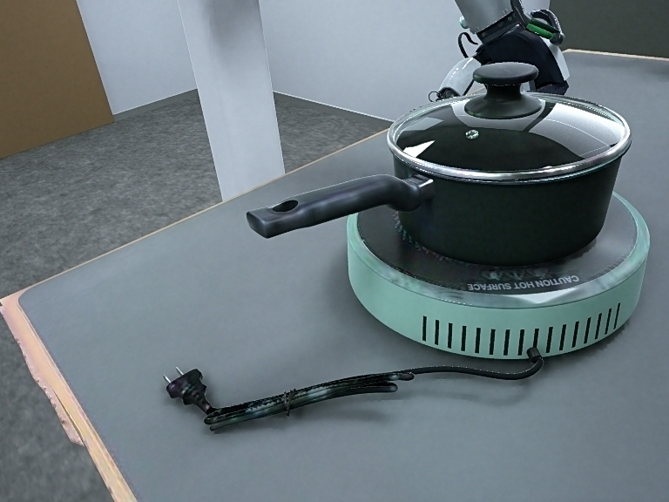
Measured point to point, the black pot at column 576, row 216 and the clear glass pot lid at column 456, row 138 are 4.2 inches apart.
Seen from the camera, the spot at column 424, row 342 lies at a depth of 18.0 inches.
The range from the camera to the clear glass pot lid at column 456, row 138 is 16.9 inches.
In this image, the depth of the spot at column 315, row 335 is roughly 19.8 inches.
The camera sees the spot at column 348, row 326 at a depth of 20.1 inches.
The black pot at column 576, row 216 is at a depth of 16.5 inches.
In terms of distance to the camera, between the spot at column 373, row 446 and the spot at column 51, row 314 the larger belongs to the spot at column 51, row 314.
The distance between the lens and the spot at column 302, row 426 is 16.4 inches.
